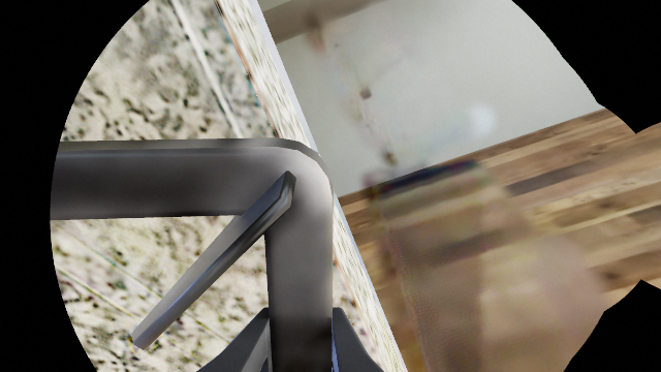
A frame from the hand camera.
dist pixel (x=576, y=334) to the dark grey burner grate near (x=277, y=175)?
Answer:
56.5 cm
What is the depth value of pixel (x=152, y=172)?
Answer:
10.1 cm
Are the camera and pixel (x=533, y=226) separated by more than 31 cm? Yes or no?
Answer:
Yes
